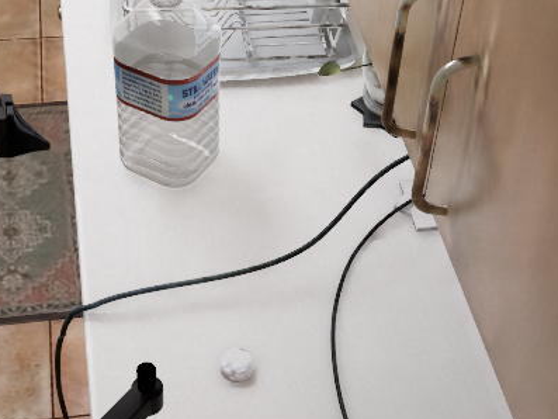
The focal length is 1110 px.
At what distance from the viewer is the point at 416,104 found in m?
1.03

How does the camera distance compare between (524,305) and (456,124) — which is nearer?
(524,305)

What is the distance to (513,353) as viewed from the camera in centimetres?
84.6

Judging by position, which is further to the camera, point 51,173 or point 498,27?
point 51,173

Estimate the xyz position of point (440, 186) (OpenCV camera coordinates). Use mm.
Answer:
(143, -21, 986)

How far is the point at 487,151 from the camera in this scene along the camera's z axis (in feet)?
2.83

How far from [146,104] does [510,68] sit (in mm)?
826

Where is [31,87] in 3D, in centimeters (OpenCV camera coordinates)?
(-73.3, -36.1, 330.9)

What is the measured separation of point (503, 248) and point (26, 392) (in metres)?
1.88

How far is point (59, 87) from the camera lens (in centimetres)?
331.6

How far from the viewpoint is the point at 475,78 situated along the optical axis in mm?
873

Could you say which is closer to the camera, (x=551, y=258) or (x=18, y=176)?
(x=551, y=258)

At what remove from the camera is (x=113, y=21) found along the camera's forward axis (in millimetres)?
1918

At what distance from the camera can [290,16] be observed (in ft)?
6.48

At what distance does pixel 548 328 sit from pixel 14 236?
7.414ft

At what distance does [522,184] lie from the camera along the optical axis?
799 millimetres

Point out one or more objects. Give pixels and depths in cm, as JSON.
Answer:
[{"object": "large clear water jug", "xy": [176, 144], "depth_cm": 157.4}, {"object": "black star tile", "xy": [374, 121], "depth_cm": 177.1}, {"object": "dish drying rack", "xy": [246, 37], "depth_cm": 184.0}]

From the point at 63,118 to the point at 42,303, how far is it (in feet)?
2.29
